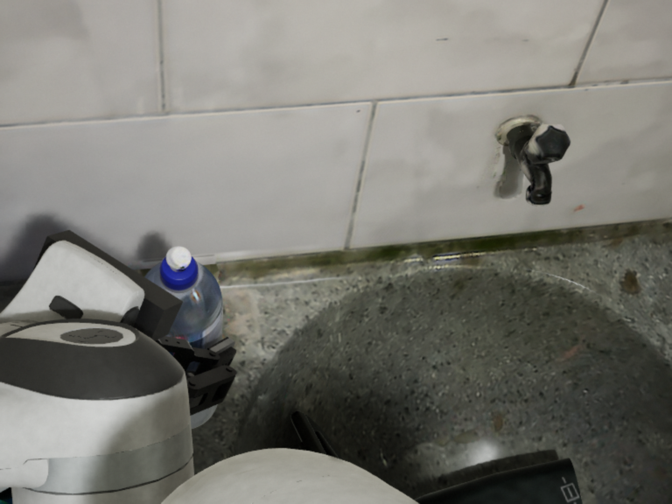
depth to the black wall tap located at (513,129): 0.96 metres
larger camera distance the surface at (385,178) or the surface at (484,349): The surface at (484,349)
depth of the surface at (423,323): 1.16 metres
the surface at (469,467) camera depth: 1.22 metres
lens-to-surface at (327,451) distance: 1.09 metres
depth to the surface at (452,334): 1.18 metres
distance from camera to the surface at (284,430): 1.10 metres
